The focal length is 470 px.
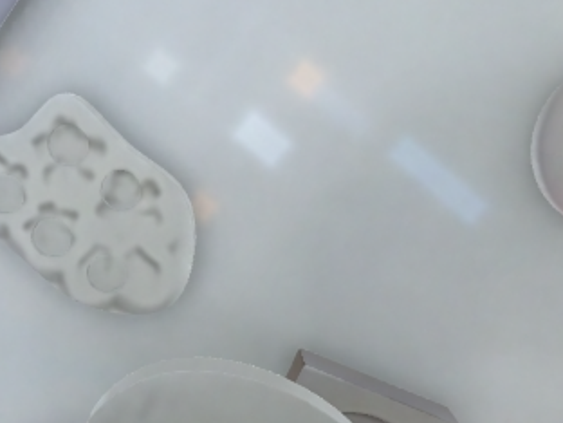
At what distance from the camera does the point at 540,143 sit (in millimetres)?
186

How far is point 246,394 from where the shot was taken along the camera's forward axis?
127 mm

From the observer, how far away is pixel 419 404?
203mm

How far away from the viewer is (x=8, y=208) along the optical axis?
0.166 meters
